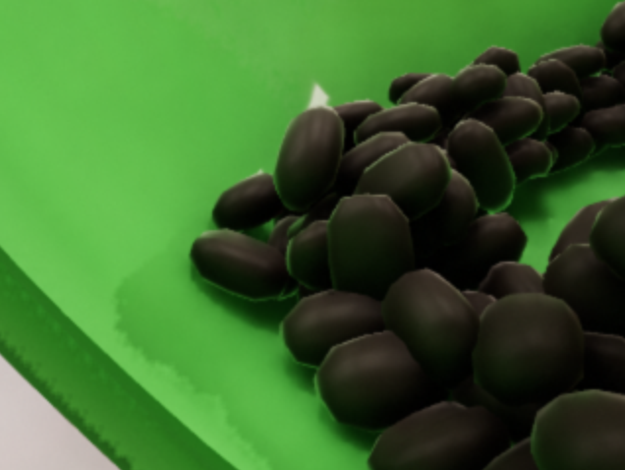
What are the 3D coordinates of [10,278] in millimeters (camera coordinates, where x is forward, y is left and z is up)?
(36, 16, -2)

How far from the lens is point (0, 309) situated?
2.9 centimetres

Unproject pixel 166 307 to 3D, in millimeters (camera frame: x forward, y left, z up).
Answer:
(54, 12, -5)

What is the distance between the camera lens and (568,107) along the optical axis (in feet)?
0.285

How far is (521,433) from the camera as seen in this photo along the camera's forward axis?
1.89 inches

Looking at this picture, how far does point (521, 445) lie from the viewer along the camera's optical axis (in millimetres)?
46

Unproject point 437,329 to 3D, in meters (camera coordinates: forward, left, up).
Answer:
(0.051, -0.008, -0.006)

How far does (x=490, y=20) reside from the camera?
0.364ft

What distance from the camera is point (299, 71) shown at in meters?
0.097

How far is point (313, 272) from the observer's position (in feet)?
0.195

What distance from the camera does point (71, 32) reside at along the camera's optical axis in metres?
0.067

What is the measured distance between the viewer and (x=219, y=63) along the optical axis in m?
0.088
